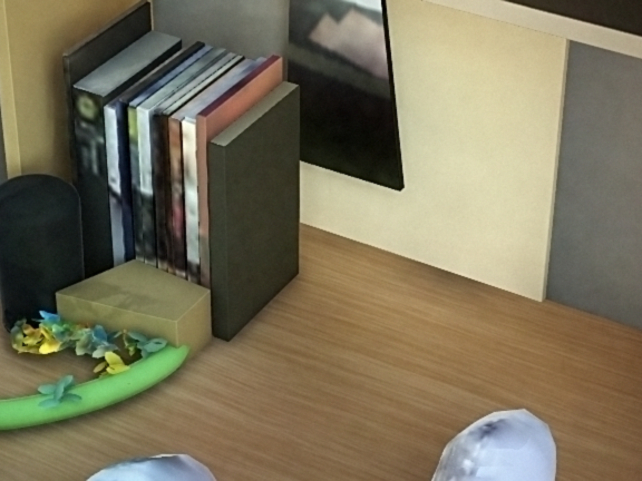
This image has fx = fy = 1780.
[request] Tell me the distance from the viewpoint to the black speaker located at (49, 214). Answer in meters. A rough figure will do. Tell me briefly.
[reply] The depth is 1.8 m.
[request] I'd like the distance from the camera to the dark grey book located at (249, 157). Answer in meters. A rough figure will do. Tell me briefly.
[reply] It's 1.8 m away.
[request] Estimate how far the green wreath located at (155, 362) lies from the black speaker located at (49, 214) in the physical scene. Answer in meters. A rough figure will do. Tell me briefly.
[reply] The distance is about 0.2 m.
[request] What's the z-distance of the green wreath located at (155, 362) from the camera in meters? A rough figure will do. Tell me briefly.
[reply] Depth: 1.8 m.
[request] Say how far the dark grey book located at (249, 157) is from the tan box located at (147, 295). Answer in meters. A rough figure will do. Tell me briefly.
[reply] Estimated: 0.2 m.
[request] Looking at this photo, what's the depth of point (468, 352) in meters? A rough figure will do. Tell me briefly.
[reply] It's 1.9 m away.
